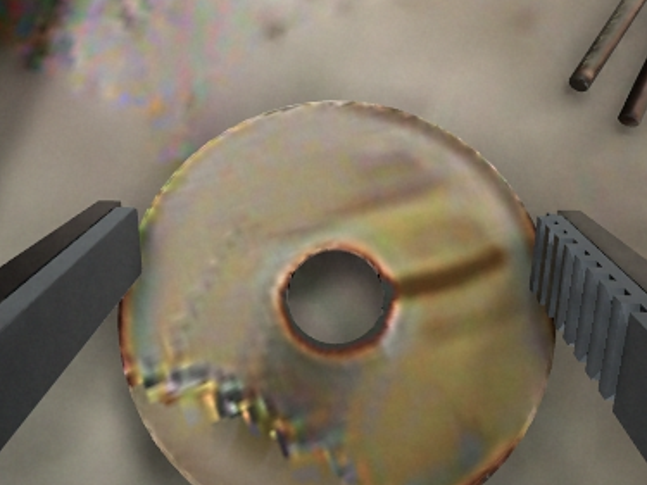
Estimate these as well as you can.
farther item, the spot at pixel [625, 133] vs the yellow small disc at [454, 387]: spot at pixel [625, 133]
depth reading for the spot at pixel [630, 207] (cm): 12.1
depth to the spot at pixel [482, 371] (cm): 9.6
